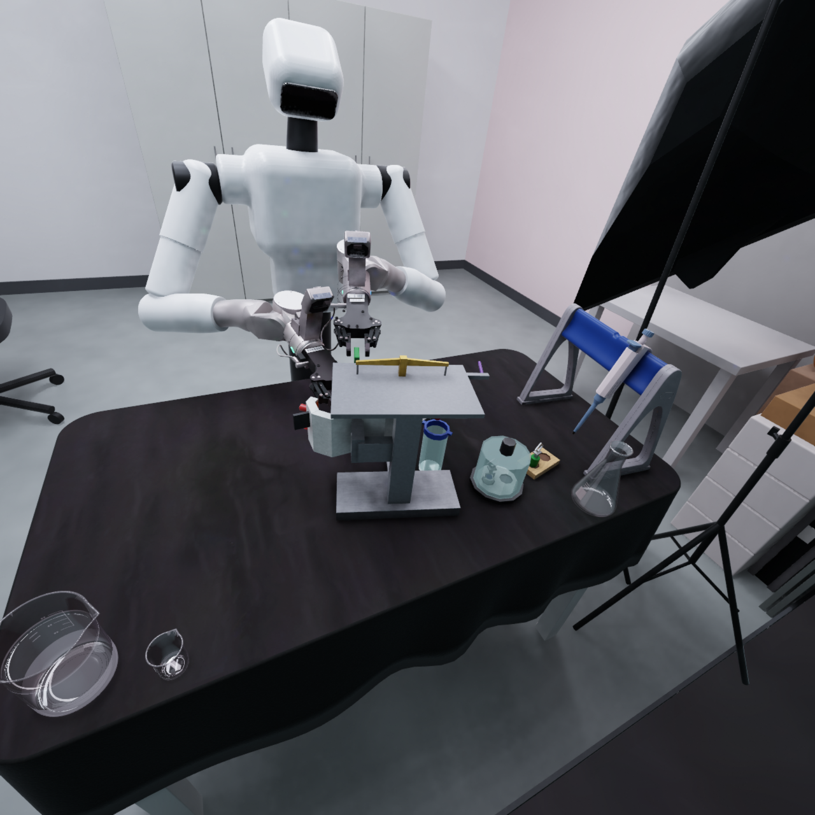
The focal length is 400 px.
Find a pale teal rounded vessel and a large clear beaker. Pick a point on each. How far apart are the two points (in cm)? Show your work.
Pale teal rounded vessel: at (503, 469), depth ≈ 72.3 cm
Large clear beaker: at (81, 655), depth ≈ 43.2 cm
Gap across the image ≈ 54.4 cm
Depth gap = 72.3 − 43.2 = 29.1 cm
Straight-line distance = √(gap across the image² + depth gap²) = √(54.4² + 29.1²) = 61.7 cm
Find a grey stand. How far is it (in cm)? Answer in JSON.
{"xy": [385, 402], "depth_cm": 61.7}
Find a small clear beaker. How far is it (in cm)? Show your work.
Location: (167, 648)
Opposite edges: (159, 635), (174, 678)
Size in pixels = √((174 − 159)² + (678 − 635)²) = 46 px
True size ≈ 5.6 cm
Depth = focal length × true size / size in pixels = 400 × 5.6 / 46 = 48.7 cm
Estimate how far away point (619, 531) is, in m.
0.823
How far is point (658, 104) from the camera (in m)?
1.138
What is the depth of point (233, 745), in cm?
61.1
